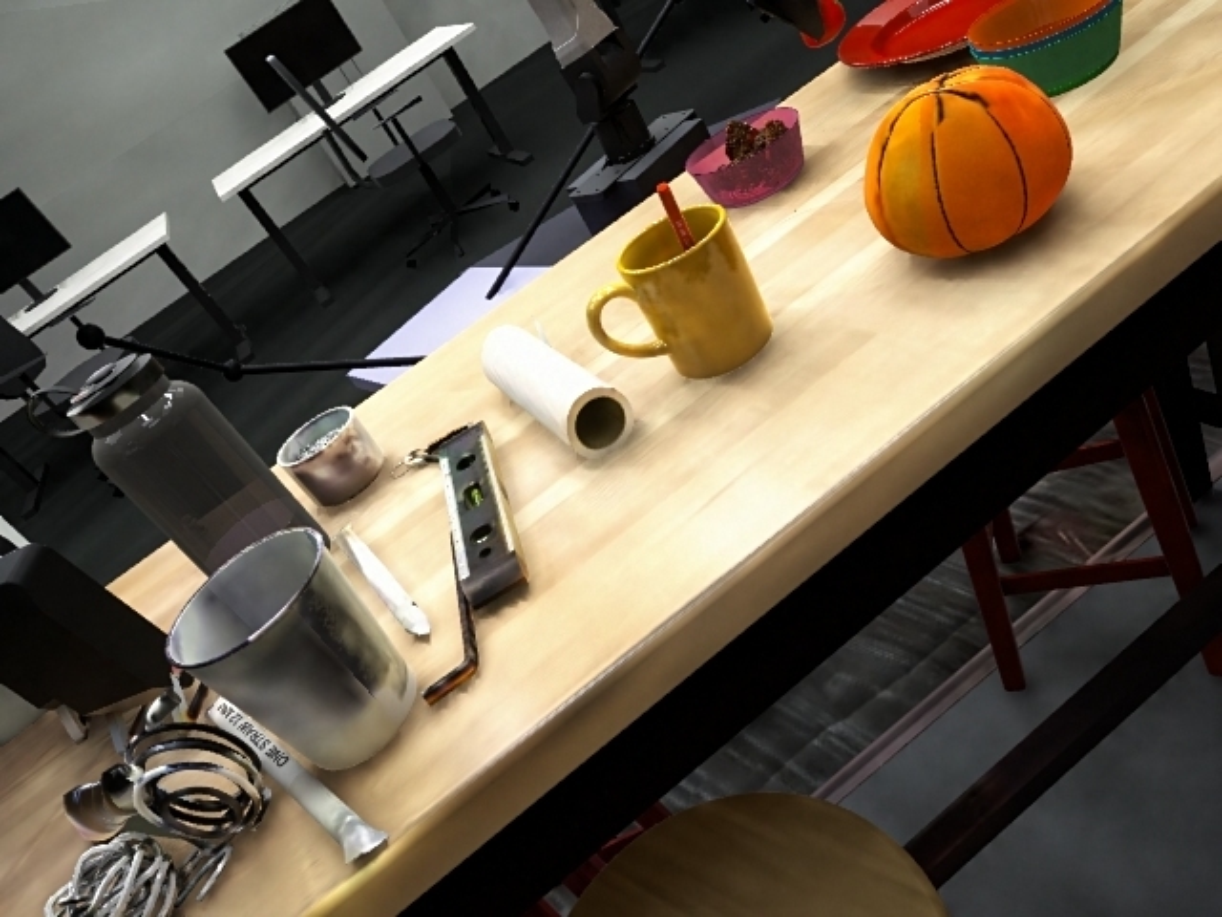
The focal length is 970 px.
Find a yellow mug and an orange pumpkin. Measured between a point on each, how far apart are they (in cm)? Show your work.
Yellow mug: pixel (686, 297), depth ≈ 67.6 cm
Orange pumpkin: pixel (934, 174), depth ≈ 62.5 cm
Gap in the image plane ≈ 17.1 cm
Depth gap = 67.6 − 62.5 = 5.1 cm
Straight-line distance = √(gap in the image plane² + depth gap²) = √(17.1² + 5.1²) = 17.8 cm
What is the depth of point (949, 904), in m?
1.32
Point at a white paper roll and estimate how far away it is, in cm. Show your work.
Pixel: (554, 404)
Edge pixels: (532, 416), (577, 365)
Span in the image = √((577 − 532)² + (416 − 365)²) = 68 px
True span ≈ 5.4 cm
Depth = focal length × true span / span in the image = 970 × 5.4 / 68 = 77.0 cm
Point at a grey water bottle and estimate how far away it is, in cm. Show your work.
Pixel: (195, 482)
Edge pixels: (162, 530), (253, 450)
Span in the image = √((253 − 162)² + (530 − 450)²) = 121 px
True span ≈ 8.9 cm
Depth = focal length × true span / span in the image = 970 × 8.9 / 121 = 71.3 cm
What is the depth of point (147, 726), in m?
0.56
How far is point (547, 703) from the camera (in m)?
0.54
